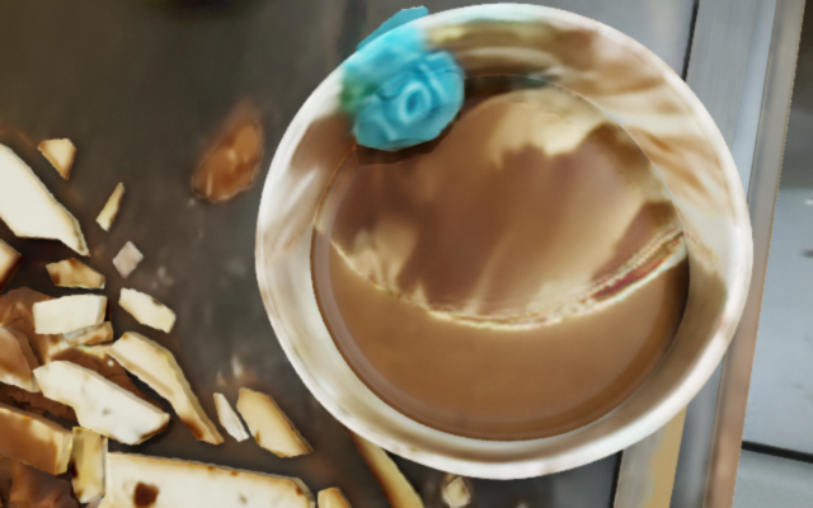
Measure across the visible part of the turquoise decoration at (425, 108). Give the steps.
Actual size ≈ 4.5 cm
Opposite edges: (359, 114), (462, 105)
Size in the image = √((462 - 359)² + (114 - 105)²) = 103 px
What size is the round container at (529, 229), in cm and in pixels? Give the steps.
Actual size ≈ 16.5 cm
Opposite edges: (284, 350), (720, 133)
Size in the image = √((720 - 284)² + (350 - 133)²) = 487 px
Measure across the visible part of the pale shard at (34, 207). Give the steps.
Actual size ≈ 4.1 cm
Opposite edges: (12, 229), (51, 193)
Size in the image = √((51 - 12)² + (229 - 193)²) = 53 px
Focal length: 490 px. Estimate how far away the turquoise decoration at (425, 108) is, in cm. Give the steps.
Distance = focal length · actual size / size in the image = 490 · 4.5 / 103 = 21.4 cm
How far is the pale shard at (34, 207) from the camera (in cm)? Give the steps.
Distance = focal length · actual size / size in the image = 490 · 4.1 / 53 = 37.9 cm
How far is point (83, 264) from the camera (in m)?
0.357
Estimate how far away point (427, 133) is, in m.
0.214
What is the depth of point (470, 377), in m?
0.200
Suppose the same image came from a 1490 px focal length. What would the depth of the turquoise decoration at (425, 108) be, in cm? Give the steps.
Distance = focal length · actual size / size in the image = 1490 · 4.5 / 103 = 65.1 cm
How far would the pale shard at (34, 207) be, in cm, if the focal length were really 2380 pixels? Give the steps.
Distance = focal length · actual size / size in the image = 2380 · 4.1 / 53 = 184.1 cm
